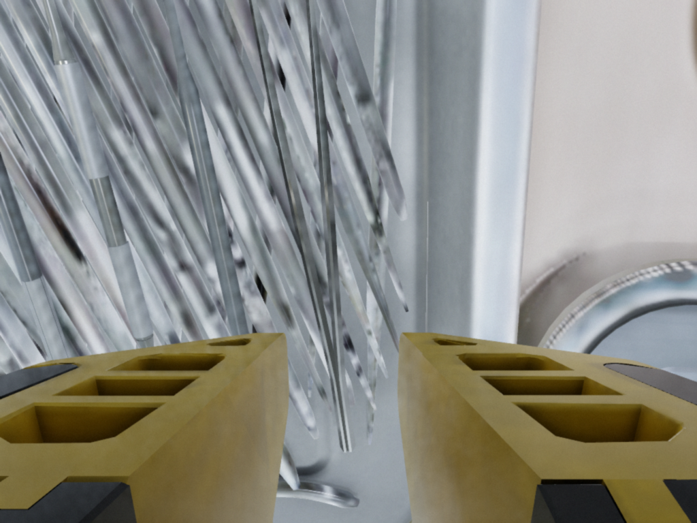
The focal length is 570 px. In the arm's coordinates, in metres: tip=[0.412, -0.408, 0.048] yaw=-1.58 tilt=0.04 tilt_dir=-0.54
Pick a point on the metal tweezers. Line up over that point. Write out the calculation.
Metal tweezers: at (325, 182)
Spot straight below the gripper: (340, 245)
Error right in the image ≈ -0.003 m
Error up in the image ≈ 0.019 m
Image right, in the arm's axes = (cos(yaw), sin(yaw)) = (cos(-1.58), sin(-1.58)) = (-0.009, -1.000)
Image up, in the arm's axes = (-sin(yaw), cos(yaw)) = (1.000, -0.009)
Move = error right · image right + error up · image up = -0.003 · (-0.009, -1.000) + 0.019 · (1.000, -0.009) = (0.019, 0.003) m
New position = tip + move = (0.412, -0.408) + (0.019, 0.003) = (0.431, -0.405) m
Distance to move = √(0.019² + 0.003²) = 0.019 m
Already lined up (within 0.02 m)? 0.019 < 0.02, so yes
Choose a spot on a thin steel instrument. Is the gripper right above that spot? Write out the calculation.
Thin steel instrument: at (335, 112)
Spot straight below the gripper: (340, 245)
Error right in the image ≈ 0.000 m
Error up in the image ≈ 0.036 m
Image right, in the arm's axes = (cos(yaw), sin(yaw)) = (cos(-1.58), sin(-1.58)) = (-0.009, -1.000)
Image up, in the arm's axes = (-sin(yaw), cos(yaw)) = (1.000, -0.009)
Move = error right · image right + error up · image up = 0.000 · (-0.009, -1.000) + 0.036 · (1.000, -0.009) = (0.036, 0.000) m
New position = tip + move = (0.412, -0.408) + (0.036, 0.000) = (0.448, -0.408) m
Distance to move = √(0.036² + 0.000²) = 0.036 m
Lined up (within 0.02 m)? 0.036 ≥ 0.02, so no
